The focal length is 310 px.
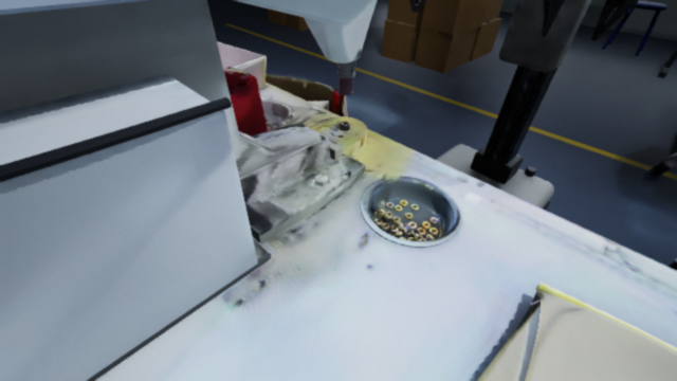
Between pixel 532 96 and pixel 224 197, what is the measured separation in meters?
1.186

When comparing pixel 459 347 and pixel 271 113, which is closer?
pixel 459 347

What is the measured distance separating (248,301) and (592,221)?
5.565ft

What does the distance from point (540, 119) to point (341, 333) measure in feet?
8.215

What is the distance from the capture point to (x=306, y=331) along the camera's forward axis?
0.258 meters

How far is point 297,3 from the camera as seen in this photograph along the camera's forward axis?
276 mm

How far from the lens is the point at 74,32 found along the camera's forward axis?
0.623ft

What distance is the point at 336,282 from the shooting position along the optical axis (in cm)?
29.6

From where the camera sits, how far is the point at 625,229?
139.9 centimetres

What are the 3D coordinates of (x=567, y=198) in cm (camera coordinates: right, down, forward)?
(113.8, 3.9, 155.1)

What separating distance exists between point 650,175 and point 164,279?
7.834ft

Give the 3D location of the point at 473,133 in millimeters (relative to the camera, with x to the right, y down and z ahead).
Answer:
(874, -367, 2022)

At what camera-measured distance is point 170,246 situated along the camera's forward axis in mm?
216

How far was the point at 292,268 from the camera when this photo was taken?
30.6 cm

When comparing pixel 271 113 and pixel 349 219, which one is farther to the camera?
pixel 271 113

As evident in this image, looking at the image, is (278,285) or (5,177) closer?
(5,177)

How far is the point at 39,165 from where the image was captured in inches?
5.50
